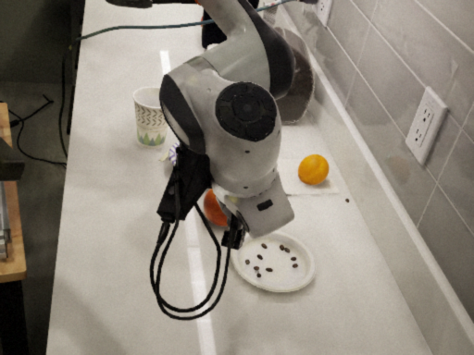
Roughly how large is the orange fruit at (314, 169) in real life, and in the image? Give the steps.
Physical size ~ 6.5 cm
Edge pixels: (298, 169), (329, 169)
Apparent size = 329 - 298 = 31 px
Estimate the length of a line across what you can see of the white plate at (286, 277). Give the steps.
Physical size ~ 15.1 cm
Edge pixels: (231, 261), (315, 261)
Apparent size = 315 - 231 = 84 px
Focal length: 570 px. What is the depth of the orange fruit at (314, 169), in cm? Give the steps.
Depth = focal length * physical size / apparent size = 570 * 6.5 / 31 = 119.5 cm
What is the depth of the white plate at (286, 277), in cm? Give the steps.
Depth = focal length * physical size / apparent size = 570 * 15.1 / 84 = 102.5 cm
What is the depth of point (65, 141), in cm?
267.9
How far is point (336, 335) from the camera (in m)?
0.90
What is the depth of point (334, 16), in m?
1.36
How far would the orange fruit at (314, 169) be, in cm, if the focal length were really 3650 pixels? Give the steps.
Depth = focal length * physical size / apparent size = 3650 * 6.5 / 31 = 765.3 cm
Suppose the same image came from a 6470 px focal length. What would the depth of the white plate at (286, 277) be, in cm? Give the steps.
Depth = focal length * physical size / apparent size = 6470 * 15.1 / 84 = 1163.1 cm
